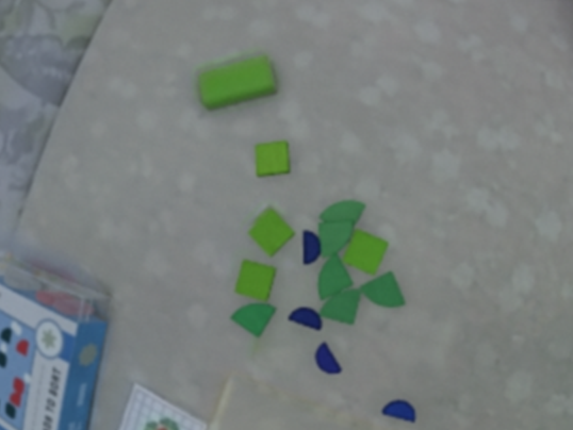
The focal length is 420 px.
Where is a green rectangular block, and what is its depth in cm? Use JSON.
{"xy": [257, 70], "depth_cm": 33.0}
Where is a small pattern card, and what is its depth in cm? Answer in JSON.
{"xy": [155, 423], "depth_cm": 29.9}
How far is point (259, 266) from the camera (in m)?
0.305
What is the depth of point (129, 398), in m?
0.309
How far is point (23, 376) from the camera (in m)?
0.297
